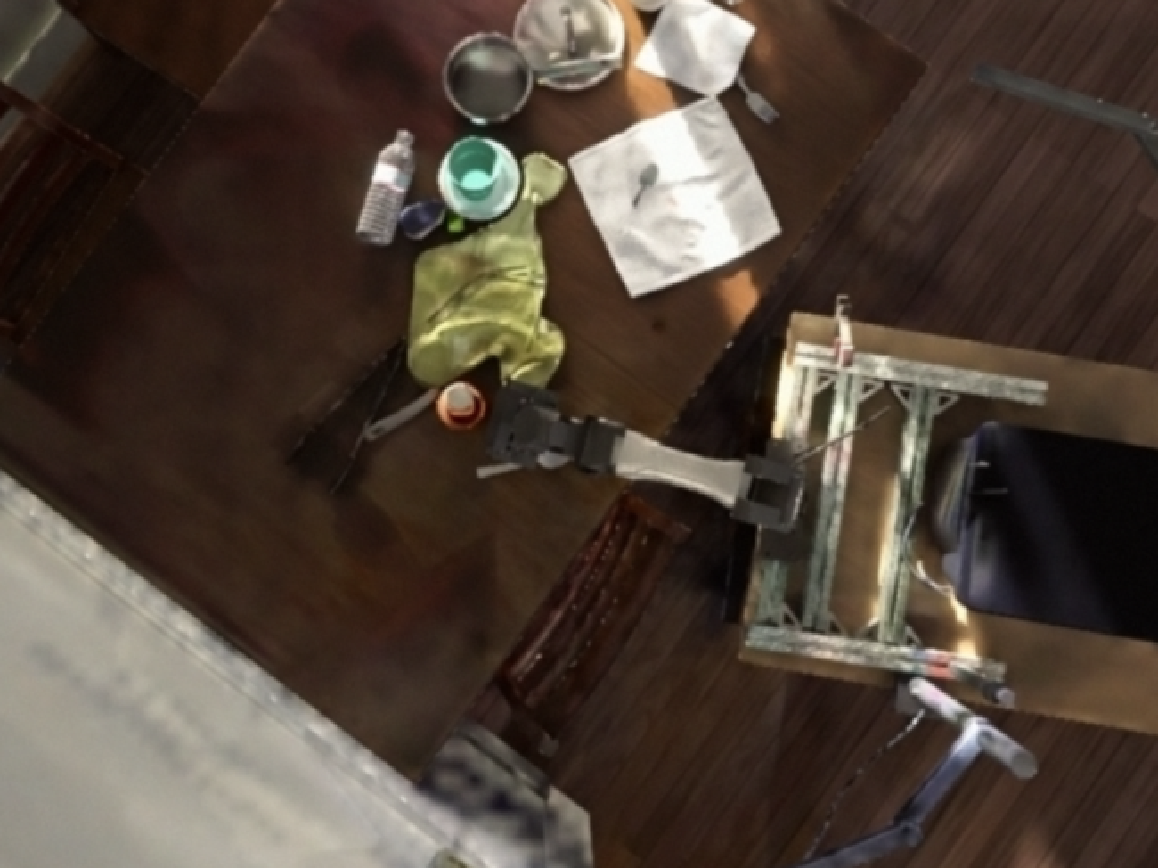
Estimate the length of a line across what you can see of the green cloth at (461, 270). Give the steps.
Real size ≈ 22.2 cm
Opposite edges: (415, 270), (544, 271)
Size in the image = sqrt((544 - 415)^2 + (271 - 270)^2) = 129 px
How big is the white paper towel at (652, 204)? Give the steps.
Real size ≈ 29.1 cm
Opposite edges: (598, 228), (751, 161)
Size in the image = sqrt((751 - 598)^2 + (228 - 161)^2) = 167 px
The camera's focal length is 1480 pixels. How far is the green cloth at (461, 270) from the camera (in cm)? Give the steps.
Depth = focal length * real size / size in the image = 1480 * 22.2 / 129 = 254.7 cm
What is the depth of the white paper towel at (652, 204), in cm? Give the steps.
Depth = focal length * real size / size in the image = 1480 * 29.1 / 167 = 257.9 cm
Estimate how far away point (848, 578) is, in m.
2.49
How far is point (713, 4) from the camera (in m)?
2.61
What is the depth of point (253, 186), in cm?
258.2
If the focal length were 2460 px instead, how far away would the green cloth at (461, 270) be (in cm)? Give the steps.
Depth = focal length * real size / size in the image = 2460 * 22.2 / 129 = 423.3 cm
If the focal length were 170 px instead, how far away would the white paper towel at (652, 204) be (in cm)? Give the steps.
Depth = focal length * real size / size in the image = 170 * 29.1 / 167 = 29.6 cm
